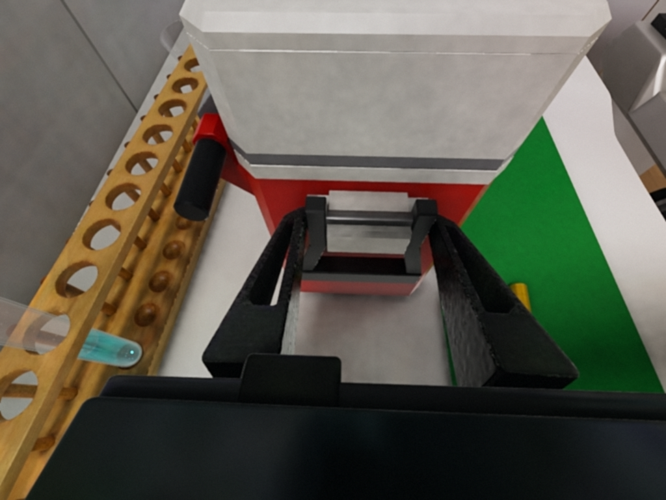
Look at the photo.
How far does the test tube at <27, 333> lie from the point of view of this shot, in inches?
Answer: 5.0 in
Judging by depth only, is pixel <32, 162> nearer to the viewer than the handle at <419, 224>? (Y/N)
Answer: N
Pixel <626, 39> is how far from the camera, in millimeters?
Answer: 458 mm
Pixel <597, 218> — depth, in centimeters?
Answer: 27.9 cm
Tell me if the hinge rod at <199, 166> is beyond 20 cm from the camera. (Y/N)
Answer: N
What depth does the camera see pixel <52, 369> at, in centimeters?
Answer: 14.0 cm
